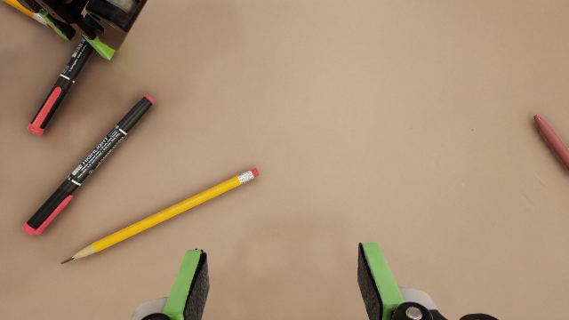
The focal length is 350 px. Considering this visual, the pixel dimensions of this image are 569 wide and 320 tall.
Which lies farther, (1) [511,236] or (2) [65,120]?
(1) [511,236]

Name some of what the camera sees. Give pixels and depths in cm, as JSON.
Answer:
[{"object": "black pen", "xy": [67, 184], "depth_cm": 26.1}, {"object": "marker", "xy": [77, 66], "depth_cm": 27.4}, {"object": "pencil", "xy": [124, 231], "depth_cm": 26.6}]

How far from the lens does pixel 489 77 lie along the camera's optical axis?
1.083 ft

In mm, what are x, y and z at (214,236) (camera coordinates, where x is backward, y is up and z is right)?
(-280, -62, -56)

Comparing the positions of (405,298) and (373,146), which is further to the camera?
(373,146)

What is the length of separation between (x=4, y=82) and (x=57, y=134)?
0.059 m

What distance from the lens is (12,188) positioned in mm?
266

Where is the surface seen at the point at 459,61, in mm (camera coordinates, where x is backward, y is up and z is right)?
(-328, 92, 164)

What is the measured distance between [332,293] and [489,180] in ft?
0.576

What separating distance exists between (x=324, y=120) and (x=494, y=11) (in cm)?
20.5

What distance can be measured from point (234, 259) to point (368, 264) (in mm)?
161

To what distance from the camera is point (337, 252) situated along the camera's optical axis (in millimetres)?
291

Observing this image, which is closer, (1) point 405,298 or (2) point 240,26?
(1) point 405,298

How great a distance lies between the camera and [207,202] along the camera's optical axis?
28.3cm

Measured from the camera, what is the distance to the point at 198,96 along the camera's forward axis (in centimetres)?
29.3

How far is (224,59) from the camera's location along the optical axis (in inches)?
11.80

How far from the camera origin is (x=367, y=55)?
1.040 feet

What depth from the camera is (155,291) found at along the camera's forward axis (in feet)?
0.885
